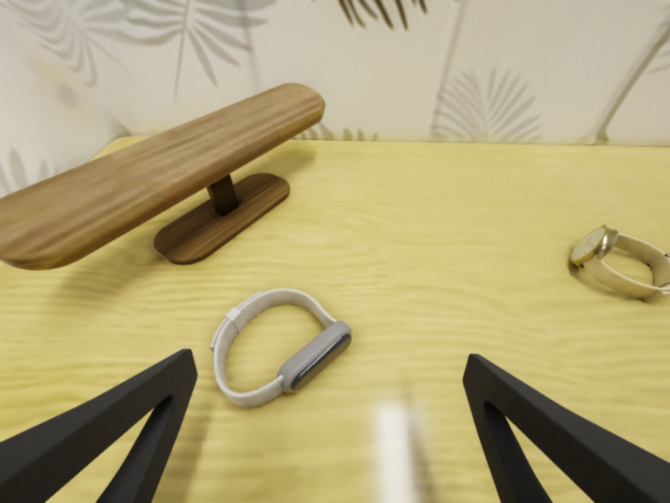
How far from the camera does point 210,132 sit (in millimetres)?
216

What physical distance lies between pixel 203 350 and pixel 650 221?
37.7 centimetres

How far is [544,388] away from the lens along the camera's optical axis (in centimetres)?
15.6

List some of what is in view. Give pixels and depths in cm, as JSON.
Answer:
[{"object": "cream band watch", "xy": [589, 246], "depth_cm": 20.3}, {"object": "brown wooden watch stand", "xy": [65, 205], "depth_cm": 15.8}, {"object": "grey band watch", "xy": [322, 356], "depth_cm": 15.1}]

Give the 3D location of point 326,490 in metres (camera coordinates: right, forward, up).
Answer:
(-0.004, 0.128, -0.107)

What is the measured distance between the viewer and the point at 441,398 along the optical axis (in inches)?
6.04

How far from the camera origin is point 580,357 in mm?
168

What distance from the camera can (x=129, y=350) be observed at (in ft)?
0.566

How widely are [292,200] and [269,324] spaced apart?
13.2 centimetres

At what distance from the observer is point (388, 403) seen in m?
0.152

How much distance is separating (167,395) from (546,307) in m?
0.220

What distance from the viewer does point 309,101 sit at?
0.889 ft

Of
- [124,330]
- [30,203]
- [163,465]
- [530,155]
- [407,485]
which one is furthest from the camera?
[530,155]

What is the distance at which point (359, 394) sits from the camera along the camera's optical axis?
0.508 feet

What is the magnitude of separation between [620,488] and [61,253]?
218 mm

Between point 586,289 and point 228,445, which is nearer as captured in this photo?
point 228,445

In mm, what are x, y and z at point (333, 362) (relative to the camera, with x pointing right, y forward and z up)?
(-1, 167, -65)

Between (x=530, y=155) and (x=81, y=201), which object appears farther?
(x=530, y=155)
